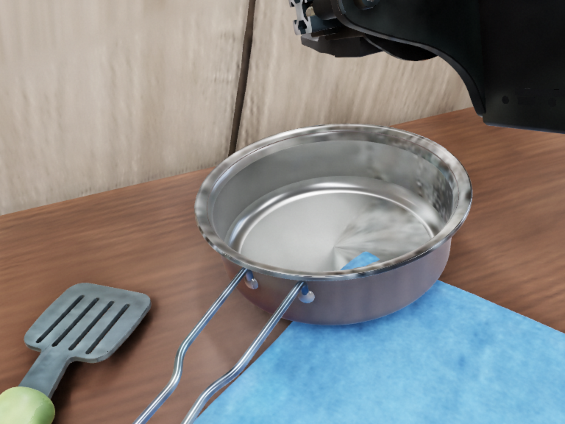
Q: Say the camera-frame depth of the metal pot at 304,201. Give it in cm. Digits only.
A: 23.0
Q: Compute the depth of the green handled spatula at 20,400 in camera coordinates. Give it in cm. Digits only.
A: 14.5
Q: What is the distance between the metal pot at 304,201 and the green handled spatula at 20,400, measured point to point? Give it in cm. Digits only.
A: 13.4
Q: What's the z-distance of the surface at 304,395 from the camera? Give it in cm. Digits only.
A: 15.2
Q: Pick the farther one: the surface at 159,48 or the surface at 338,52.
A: surface at 159,48
